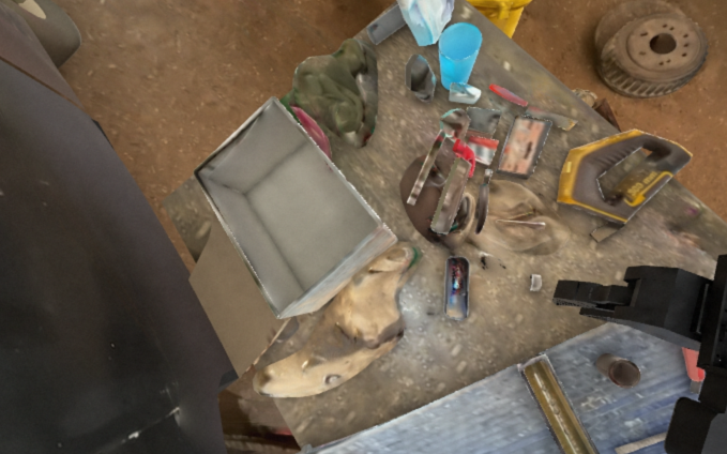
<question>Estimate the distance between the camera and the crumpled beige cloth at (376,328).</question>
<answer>roughly 548 mm</answer>
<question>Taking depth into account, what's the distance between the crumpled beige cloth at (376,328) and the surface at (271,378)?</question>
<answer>roughly 221 mm</answer>
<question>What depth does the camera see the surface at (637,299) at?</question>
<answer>roughly 300 mm</answer>
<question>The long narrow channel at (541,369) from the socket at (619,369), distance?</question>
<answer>roughly 97 mm</answer>
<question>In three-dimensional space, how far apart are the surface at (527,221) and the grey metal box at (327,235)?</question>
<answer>roughly 356 mm</answer>
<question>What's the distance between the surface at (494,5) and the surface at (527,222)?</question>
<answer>roughly 753 mm</answer>
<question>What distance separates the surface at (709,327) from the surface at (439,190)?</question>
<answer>roughly 359 mm</answer>
